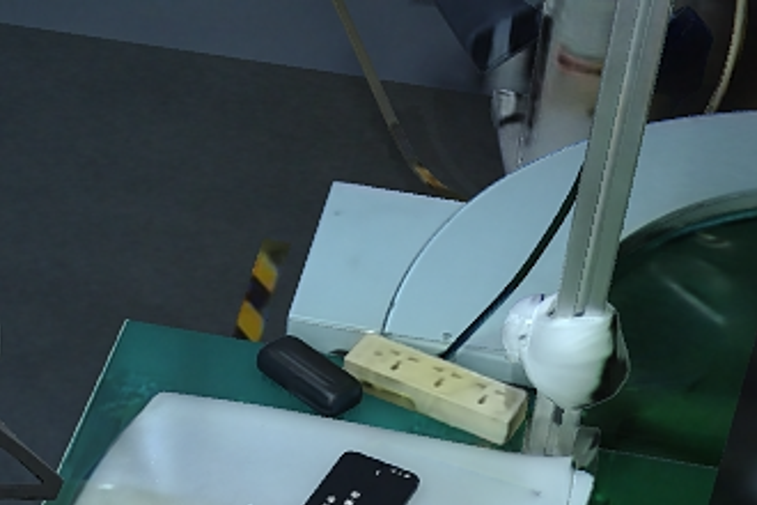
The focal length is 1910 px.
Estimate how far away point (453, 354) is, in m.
1.813
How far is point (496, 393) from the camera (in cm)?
176.5
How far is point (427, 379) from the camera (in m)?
1.774
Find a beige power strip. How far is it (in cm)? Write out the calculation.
Position in the image: (494, 405)
Endpoints: (346, 354), (522, 421)
Size in pixels = sqrt((522 - 346)^2 + (421 - 354)^2) = 188 px
Physical size ≈ 17.6 cm
Depth = focal length * physical size / size in pixels = 1910 * 17.6 / 188 = 178.8 cm
